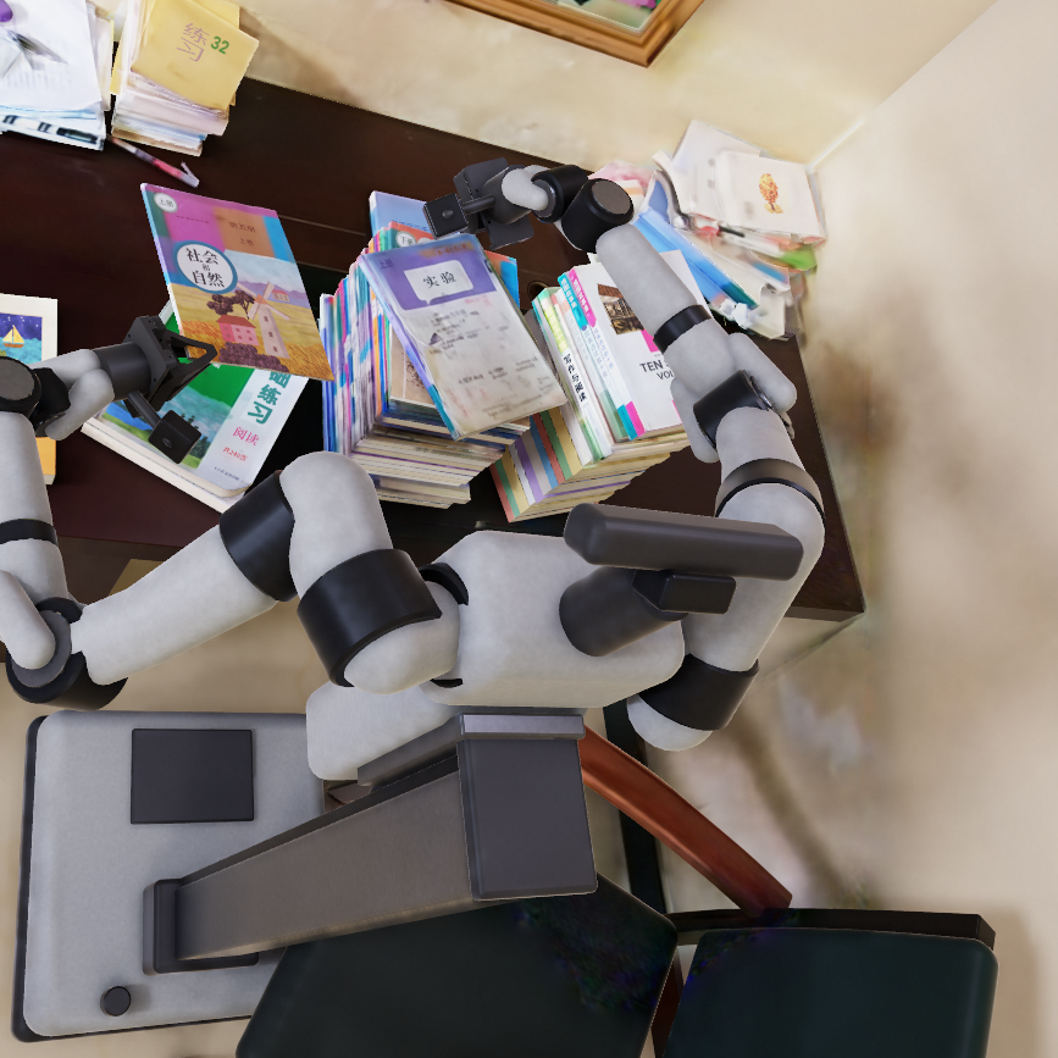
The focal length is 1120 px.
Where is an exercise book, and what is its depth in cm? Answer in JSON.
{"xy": [197, 44], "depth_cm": 154.7}
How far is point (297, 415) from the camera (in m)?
1.518
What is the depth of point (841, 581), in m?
1.857
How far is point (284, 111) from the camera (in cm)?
173.0
